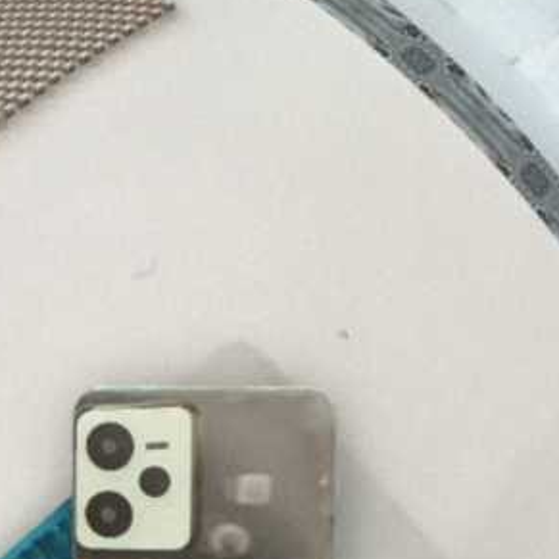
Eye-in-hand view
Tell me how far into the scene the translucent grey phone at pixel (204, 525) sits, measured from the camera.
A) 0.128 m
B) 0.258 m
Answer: A
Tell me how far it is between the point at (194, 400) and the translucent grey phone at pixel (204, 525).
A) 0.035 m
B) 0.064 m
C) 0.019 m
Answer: A
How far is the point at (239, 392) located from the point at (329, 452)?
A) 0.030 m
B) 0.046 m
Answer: A
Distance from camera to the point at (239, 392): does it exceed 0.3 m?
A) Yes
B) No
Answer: B
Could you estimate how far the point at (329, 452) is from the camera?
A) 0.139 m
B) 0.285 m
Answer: A
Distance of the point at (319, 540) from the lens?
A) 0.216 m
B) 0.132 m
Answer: B
